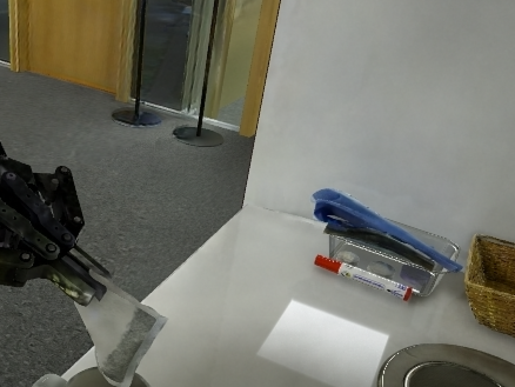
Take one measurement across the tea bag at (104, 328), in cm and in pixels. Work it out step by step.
True size ≈ 5.2 cm
Endpoints: (80, 315), (145, 352)
Apparent size = √((145 − 80)² + (352 − 315)²) = 75 px
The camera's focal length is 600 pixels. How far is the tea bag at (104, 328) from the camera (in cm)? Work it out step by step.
Depth = focal length × true size / apparent size = 600 × 5.2 / 75 = 41.6 cm
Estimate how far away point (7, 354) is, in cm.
192.7
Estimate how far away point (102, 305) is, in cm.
39.6
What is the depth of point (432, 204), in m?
0.88
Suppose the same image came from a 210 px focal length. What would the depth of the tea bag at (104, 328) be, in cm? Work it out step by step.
Depth = focal length × true size / apparent size = 210 × 5.2 / 75 = 14.6 cm
